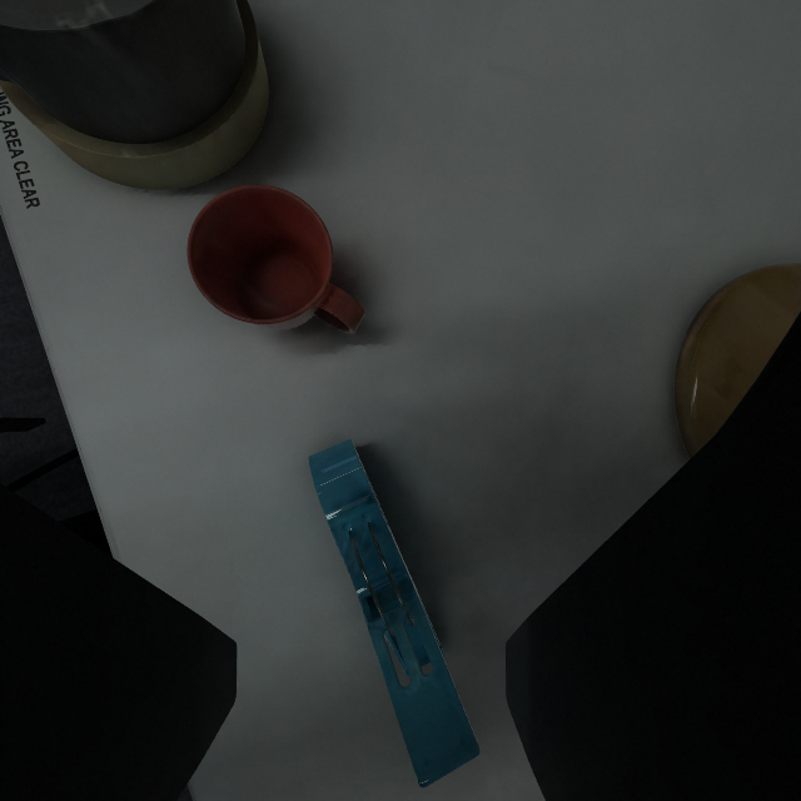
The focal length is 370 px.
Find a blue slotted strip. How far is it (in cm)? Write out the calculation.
Location: (381, 582)
Opposite edges: (365, 620), (421, 601)
Apparent size = sqrt((421 - 365)**2 + (620 - 601)**2) = 59 px
Physical size ~ 2.3 cm
Depth = focal length * physical size / apparent size = 370 * 2.3 / 59 = 14.4 cm
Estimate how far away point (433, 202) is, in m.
0.210
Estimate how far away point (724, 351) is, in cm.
21.2
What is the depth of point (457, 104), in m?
0.215
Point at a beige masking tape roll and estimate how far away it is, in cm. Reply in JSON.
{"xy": [223, 138], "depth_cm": 17.8}
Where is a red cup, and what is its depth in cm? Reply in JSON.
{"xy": [238, 239], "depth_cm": 17.7}
